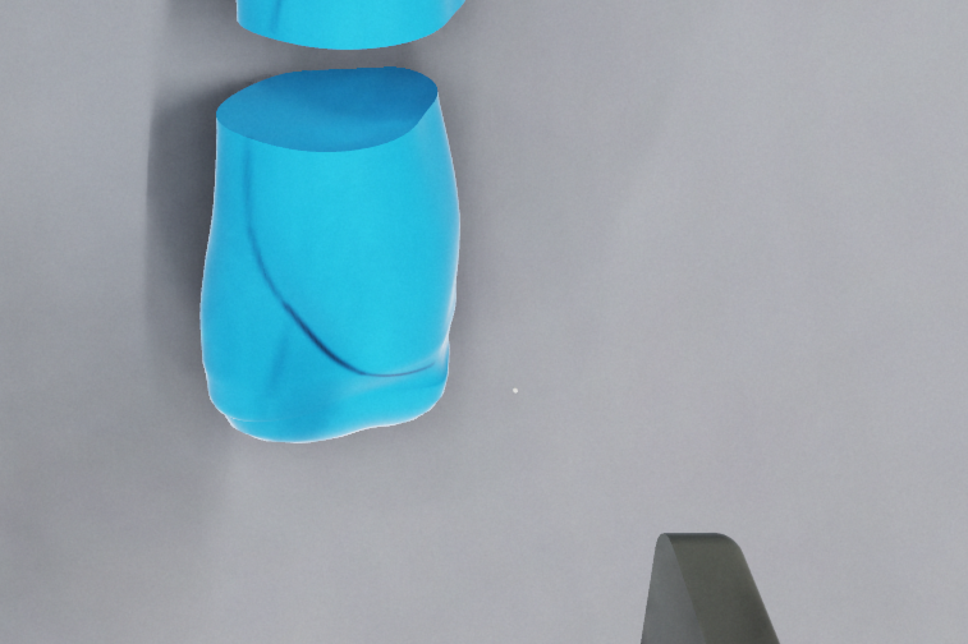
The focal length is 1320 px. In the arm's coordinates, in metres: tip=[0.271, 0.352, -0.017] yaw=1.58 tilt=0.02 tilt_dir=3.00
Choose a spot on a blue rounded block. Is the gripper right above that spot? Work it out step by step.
Blue rounded block: pixel (288, 267)
Going straight down, the gripper lands at: (305, 322)
Error right in the picture ≈ -0.002 m
Error up in the picture ≈ 0.009 m
Picture right, in the arm's axes = (cos(yaw), sin(yaw)) = (cos(1.58), sin(1.58)) = (-0.009, 1.000)
Picture up, in the arm's axes = (-sin(yaw), cos(yaw)) = (-1.000, -0.009)
Move = error right × picture right + error up × picture up = -0.002 × (-0.009, 1.000) + 0.009 × (-1.000, -0.009) = (-0.009, -0.002) m
New position = tip + move = (0.271, 0.352) + (-0.009, -0.002) = (0.262, 0.350) m
Distance to move = √((-0.009)² + (-0.002)²) = 0.009 m
Lined up (within 0.02 m)? 0.009 < 0.02, so yes
